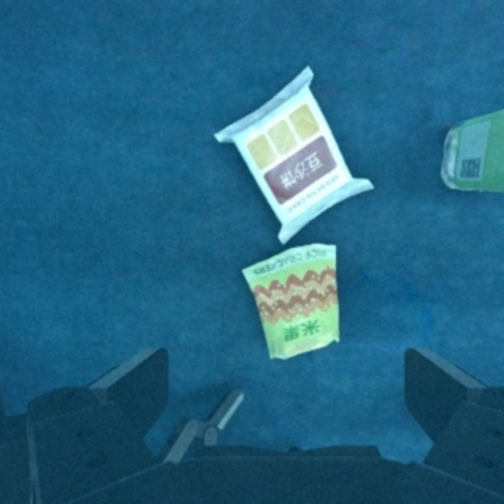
I'm curious how wide the yellow green snack packet at pixel (276, 287) is.
[A] 7.6 centimetres
[B] 3.5 centimetres
A
Tell me the distance from the viewpoint to the white snack packet at pixel (303, 171).
[A] 56.8 centimetres
[B] 12.3 centimetres
[C] 26.4 centimetres
C
How far do you reckon the yellow green snack packet at pixel (276, 287) is from the clear drink bottle at pixel (496, 149)?
[A] 7.9 centimetres
[B] 19.6 centimetres
[C] 12.4 centimetres
B
